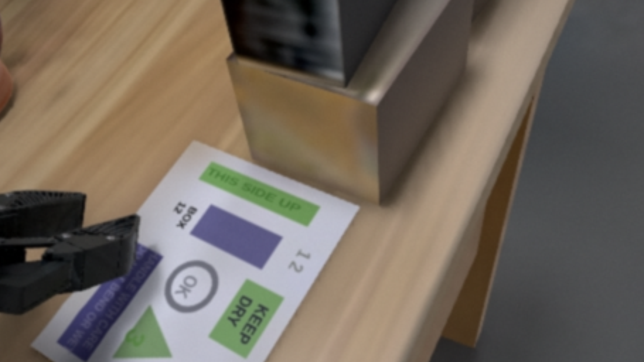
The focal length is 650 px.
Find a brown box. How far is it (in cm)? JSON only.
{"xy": [408, 54], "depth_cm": 38.8}
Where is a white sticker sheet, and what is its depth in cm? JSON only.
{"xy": [231, 260], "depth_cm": 43.0}
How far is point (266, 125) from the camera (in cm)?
43.7
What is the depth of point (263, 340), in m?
0.395
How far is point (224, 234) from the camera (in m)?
0.443
